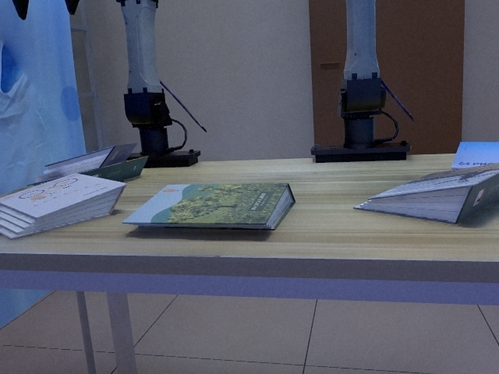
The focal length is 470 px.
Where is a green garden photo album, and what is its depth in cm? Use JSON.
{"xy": [196, 202], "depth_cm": 59.1}
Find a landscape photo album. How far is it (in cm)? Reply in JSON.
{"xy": [473, 188], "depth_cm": 49.8}
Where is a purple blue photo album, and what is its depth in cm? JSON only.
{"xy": [69, 166], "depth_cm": 82.7}
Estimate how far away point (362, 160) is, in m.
0.961
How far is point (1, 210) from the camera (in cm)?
67.4
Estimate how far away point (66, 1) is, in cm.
76.0
